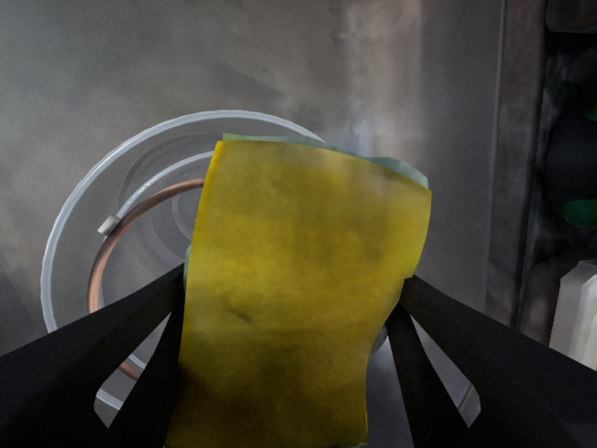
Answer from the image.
1. As seen in the photo, which lies farther from the camera: the point at (385,50) or the point at (331,256)?
The point at (385,50) is farther.
2. Range to the brown turntable roller ring at (111,227)?
Somewhere near 6.7 in.
3. Tell me how far into the scene the point at (420,182) sits, measured from the camera.
It's roughly 4.0 in from the lens.
4. I wonder if the point at (330,301) is further away from the camera than the point at (49,225).
no
5. please estimate depth for the point at (172,410)
Close to 3.7 in.
